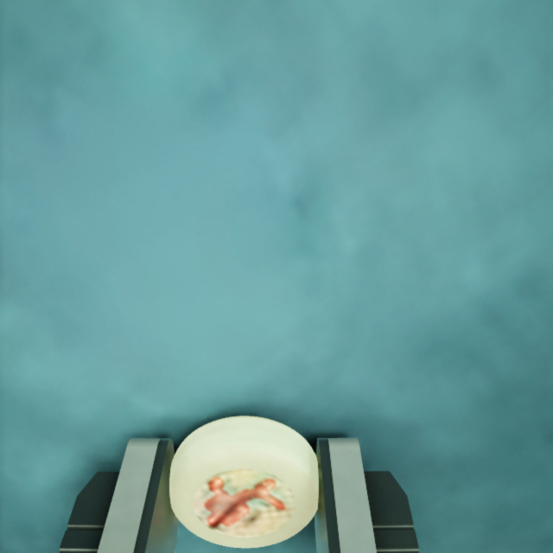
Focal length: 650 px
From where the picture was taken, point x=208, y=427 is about 10.8 centimetres away.
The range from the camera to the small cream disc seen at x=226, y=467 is 10.4 centimetres.
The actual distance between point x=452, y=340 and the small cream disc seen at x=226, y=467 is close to 4.2 centimetres.
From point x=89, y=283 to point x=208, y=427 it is 3.1 centimetres.
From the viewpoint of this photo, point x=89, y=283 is 9.8 centimetres away.
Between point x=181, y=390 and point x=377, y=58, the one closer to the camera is point x=377, y=58.
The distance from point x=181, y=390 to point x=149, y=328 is 1.4 centimetres.
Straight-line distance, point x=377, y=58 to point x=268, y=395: 5.8 centimetres.
